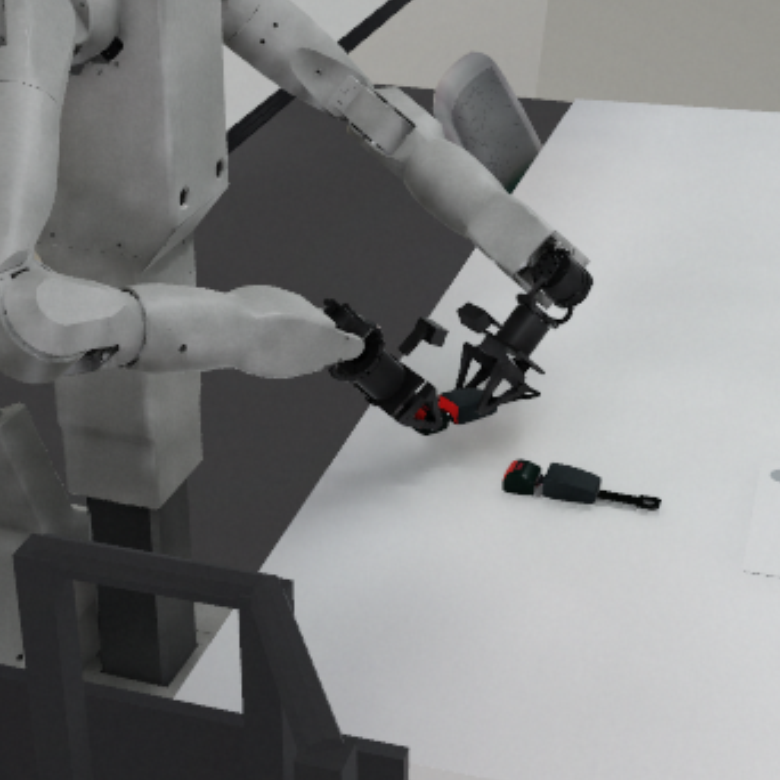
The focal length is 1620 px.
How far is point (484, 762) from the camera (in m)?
1.716
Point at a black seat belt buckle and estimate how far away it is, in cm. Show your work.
Position in the image: (557, 480)
Opposite edges: (545, 478), (661, 502)
Size in pixels = sqrt((661 - 545)**2 + (502 - 478)**2) = 118 px
Real size ~ 15.8 cm
Distance = focal length * real size / size in pixels = 1620 * 15.8 / 118 = 216.9 cm
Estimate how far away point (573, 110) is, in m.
3.723
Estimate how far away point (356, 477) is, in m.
2.243
